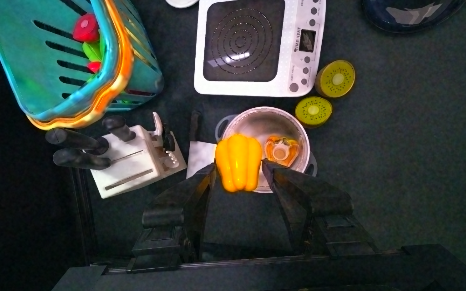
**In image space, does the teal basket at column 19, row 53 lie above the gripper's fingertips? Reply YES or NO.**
YES

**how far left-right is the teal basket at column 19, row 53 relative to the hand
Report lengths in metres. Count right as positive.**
-0.312

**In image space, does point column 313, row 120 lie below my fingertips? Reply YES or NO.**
NO

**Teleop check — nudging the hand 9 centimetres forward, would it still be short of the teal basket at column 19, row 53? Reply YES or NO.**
YES

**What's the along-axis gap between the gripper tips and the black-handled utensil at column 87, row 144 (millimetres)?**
7

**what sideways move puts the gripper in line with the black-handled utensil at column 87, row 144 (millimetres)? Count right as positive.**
-150

